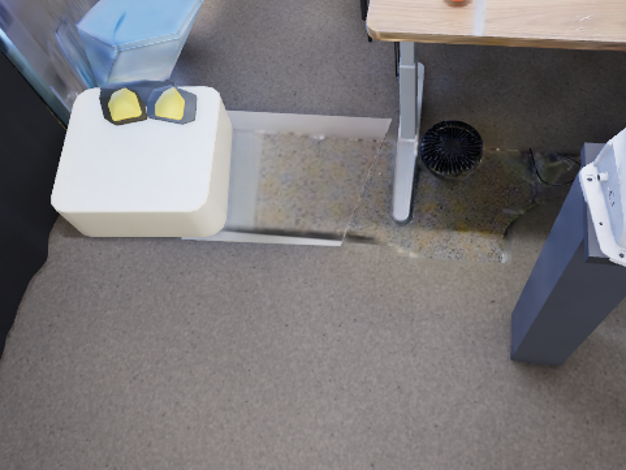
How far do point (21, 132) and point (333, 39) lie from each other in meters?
1.161

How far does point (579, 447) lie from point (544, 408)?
129mm

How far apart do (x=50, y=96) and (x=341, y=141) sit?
3.270 ft

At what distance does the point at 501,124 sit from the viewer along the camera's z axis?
2010 mm

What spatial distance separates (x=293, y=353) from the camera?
1.762 metres

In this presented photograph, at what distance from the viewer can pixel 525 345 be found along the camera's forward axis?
150.4 centimetres

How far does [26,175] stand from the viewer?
1916 millimetres

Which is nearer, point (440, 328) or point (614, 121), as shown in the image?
point (440, 328)

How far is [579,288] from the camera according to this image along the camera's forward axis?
3.674ft

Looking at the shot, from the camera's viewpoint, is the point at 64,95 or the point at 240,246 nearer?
the point at 240,246

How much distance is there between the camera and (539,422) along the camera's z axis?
156.5 cm

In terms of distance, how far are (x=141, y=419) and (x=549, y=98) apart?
1714 millimetres

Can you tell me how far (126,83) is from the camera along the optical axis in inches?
81.86

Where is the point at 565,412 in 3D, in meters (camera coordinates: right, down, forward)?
(0.696, 0.488, 1.565)

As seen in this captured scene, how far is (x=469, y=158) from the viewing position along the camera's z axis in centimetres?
190.6

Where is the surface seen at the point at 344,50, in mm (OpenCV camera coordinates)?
(123, -717, 2268)

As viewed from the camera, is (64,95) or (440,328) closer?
(440,328)
